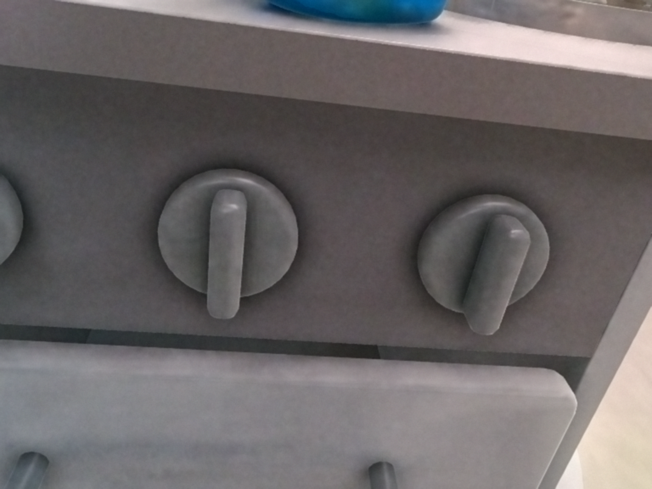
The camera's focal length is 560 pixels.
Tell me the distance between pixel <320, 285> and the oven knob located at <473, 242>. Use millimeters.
Around 46 mm, point to point.

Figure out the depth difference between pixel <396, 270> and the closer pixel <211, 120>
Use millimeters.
Looks like 27 mm.

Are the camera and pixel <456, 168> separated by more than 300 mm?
no

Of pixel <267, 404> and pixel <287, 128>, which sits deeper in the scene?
Pixel <267, 404> is farther.

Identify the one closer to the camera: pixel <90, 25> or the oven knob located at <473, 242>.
It's pixel <90, 25>.

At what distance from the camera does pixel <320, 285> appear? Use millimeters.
I'd say 164 mm.

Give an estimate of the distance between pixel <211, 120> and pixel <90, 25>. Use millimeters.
My estimate is 33 mm.

